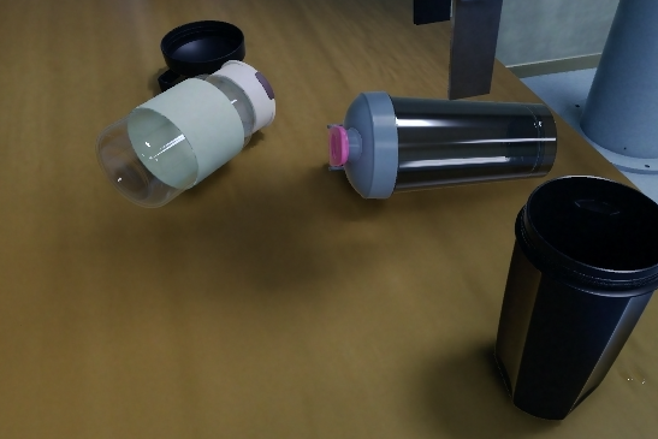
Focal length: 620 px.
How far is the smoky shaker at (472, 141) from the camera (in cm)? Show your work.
Actual size ≈ 7.4 cm
Endpoints: (471, 101), (475, 185)
Apparent size = √((475 − 471)² + (185 − 101)²) = 84 px
Depth = focal length × actual size ÷ apparent size = 620 × 7.4 ÷ 84 = 54.6 cm
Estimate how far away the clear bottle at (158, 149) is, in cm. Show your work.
Actual size ≈ 13.7 cm
Endpoints: (110, 182), (244, 93)
Apparent size = √((244 − 110)² + (182 − 93)²) = 161 px
Depth = focal length × actual size ÷ apparent size = 620 × 13.7 ÷ 161 = 52.8 cm
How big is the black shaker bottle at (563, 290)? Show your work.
Actual size ≈ 15.1 cm
Endpoints: (505, 382), (630, 187)
Apparent size = √((630 − 505)² + (382 − 187)²) = 232 px
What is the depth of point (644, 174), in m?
1.069
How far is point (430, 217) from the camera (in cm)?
55.2
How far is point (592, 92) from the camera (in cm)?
110.8
